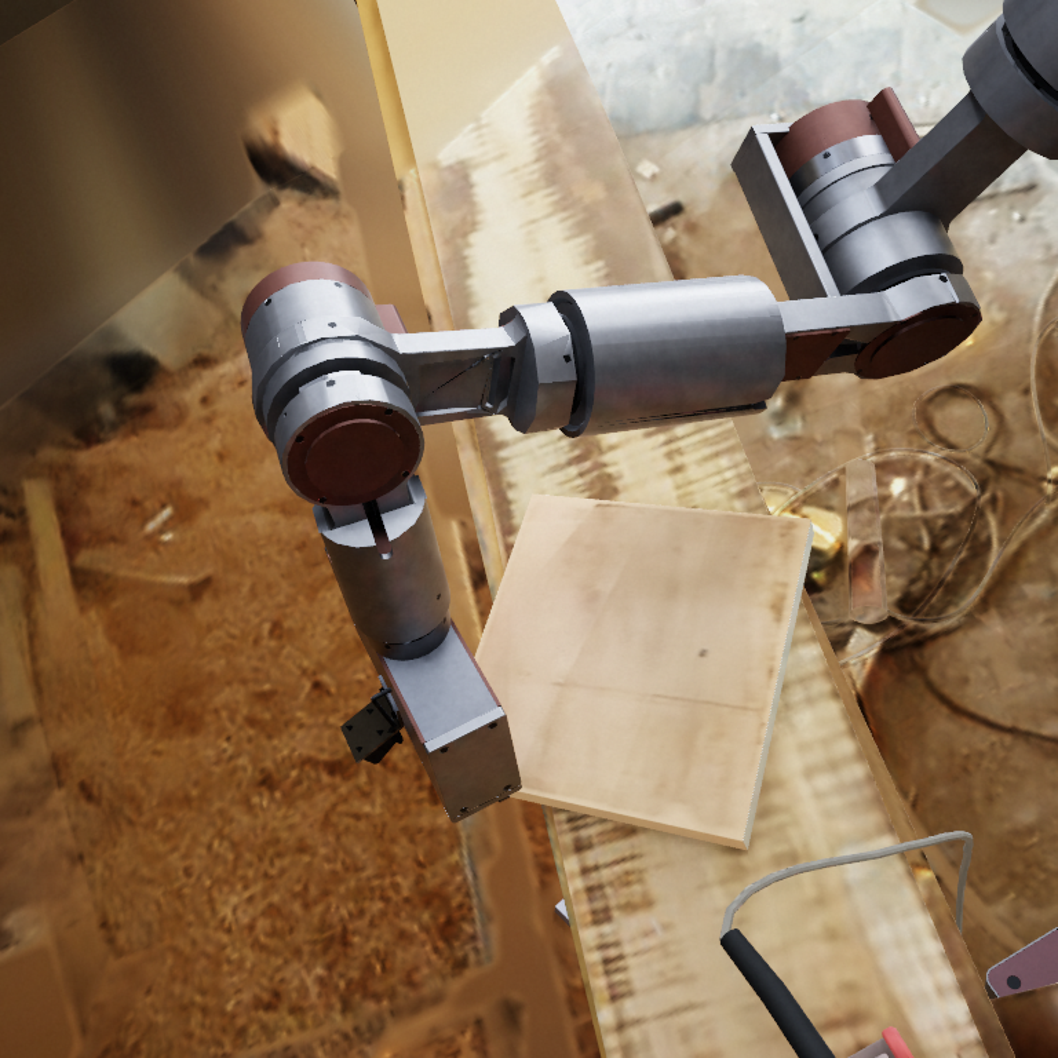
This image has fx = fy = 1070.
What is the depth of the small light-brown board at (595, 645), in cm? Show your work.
Physical size ≈ 20.6 cm
Opposite edges: (486, 623), (782, 685)
Apparent size = √((782 - 486)² + (685 - 623)²) = 302 px
Depth = focal length · physical size / apparent size = 1070 · 20.6 / 302 = 73.0 cm
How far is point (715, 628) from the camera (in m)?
0.684
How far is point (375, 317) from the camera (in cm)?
49.7
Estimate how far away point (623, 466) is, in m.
0.800
